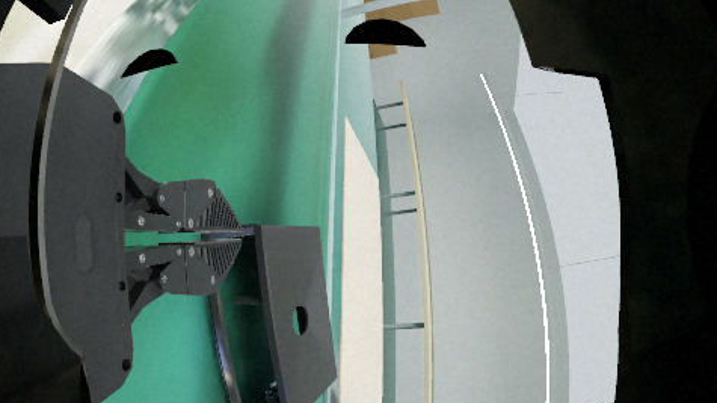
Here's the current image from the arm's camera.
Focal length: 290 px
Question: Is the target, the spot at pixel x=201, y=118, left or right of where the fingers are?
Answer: left

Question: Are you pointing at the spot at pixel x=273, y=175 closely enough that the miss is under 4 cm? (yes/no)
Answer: no

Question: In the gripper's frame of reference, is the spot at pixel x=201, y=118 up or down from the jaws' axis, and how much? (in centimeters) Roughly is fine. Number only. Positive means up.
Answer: 12

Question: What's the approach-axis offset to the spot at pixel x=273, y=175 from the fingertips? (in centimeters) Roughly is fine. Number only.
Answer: 20

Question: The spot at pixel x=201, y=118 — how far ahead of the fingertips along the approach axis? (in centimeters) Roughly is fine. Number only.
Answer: 7

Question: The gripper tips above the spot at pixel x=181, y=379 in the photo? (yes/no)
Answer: yes

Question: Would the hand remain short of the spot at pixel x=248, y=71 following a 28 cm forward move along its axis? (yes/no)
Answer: no

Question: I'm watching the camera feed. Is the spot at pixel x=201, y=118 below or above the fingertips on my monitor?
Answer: above

